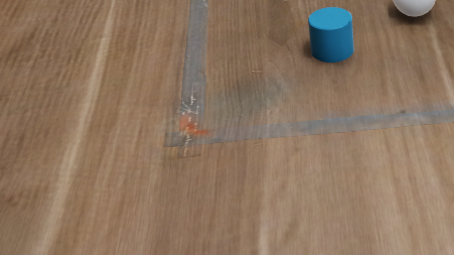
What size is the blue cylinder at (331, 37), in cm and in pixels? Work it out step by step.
True span ≈ 5.6 cm
Edge pixels: (329, 7), (333, 62)
Apparent span = sqrt((333 - 329)^2 + (62 - 7)^2) = 55 px
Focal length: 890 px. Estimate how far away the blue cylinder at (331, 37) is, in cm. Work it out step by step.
Depth = focal length * true span / apparent span = 890 * 5.6 / 55 = 90.6 cm
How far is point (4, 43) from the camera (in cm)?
94.5
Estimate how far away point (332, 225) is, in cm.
67.4
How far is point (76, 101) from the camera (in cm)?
84.2
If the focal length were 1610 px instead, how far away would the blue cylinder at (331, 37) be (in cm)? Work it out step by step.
Depth = focal length * true span / apparent span = 1610 * 5.6 / 55 = 163.9 cm
